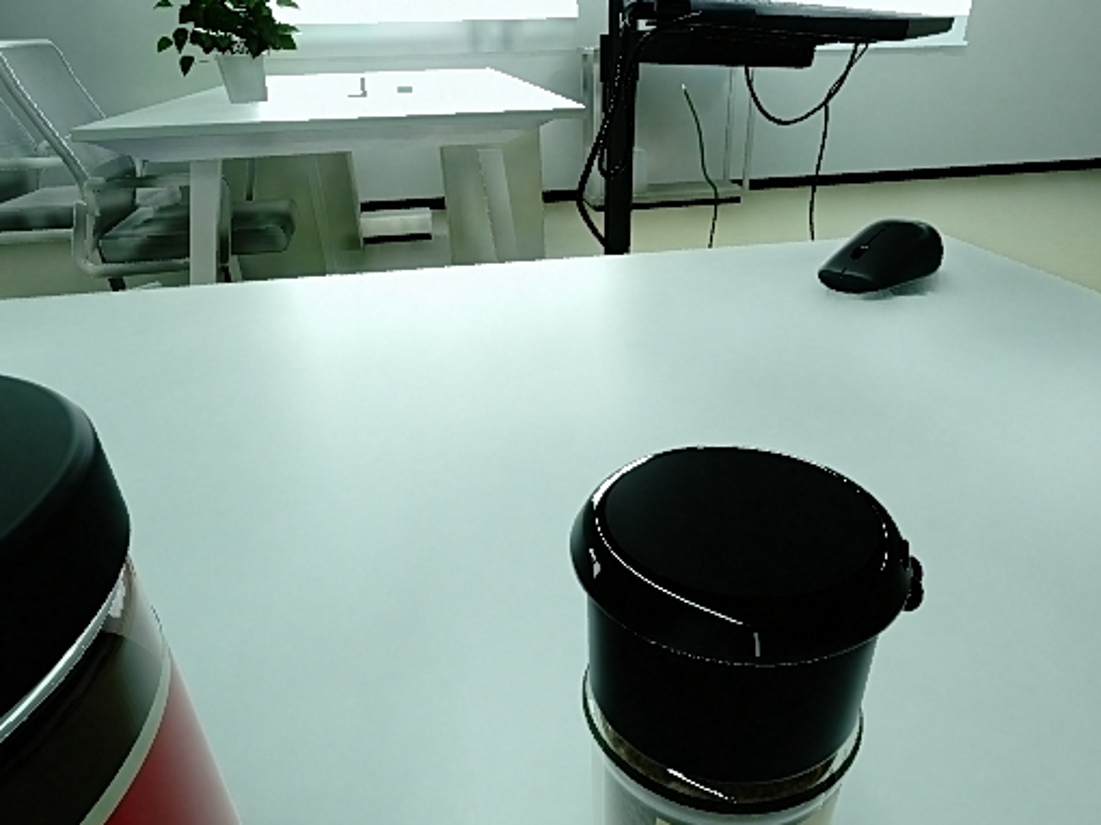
How far back from the lens is the black computer mouse? Give it in centimeters. -> 50.8 cm.
I need the length of the black computer mouse. Give it in centimeters. -> 8.7 cm.
